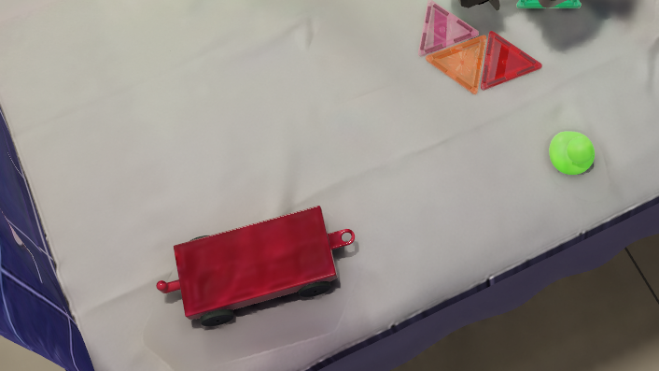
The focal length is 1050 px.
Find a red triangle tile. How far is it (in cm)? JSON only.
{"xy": [502, 68], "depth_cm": 115.3}
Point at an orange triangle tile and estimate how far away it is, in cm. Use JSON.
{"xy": [469, 52], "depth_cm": 116.3}
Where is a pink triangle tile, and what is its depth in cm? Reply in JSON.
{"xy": [452, 28], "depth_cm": 117.6}
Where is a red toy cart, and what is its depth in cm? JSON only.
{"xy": [308, 266], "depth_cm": 103.8}
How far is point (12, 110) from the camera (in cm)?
116.9
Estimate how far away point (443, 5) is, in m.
1.195
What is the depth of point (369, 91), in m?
1.156
